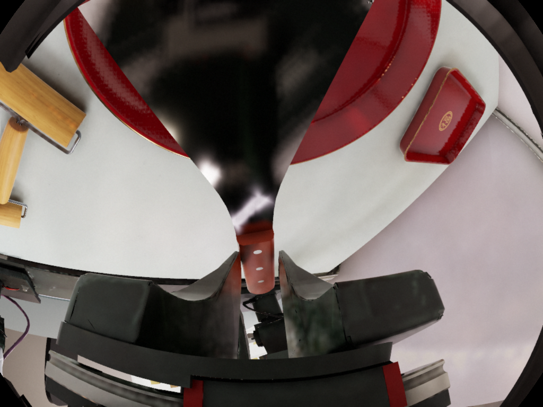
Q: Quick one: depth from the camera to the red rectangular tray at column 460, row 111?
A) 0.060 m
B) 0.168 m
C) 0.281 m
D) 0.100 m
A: C
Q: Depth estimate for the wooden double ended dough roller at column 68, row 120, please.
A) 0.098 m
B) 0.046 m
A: A
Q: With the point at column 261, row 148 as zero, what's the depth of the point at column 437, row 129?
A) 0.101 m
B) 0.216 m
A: B
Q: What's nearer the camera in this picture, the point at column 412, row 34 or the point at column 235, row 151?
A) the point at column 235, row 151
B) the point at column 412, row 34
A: A
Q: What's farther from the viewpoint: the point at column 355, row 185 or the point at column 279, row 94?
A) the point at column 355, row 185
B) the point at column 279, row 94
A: A
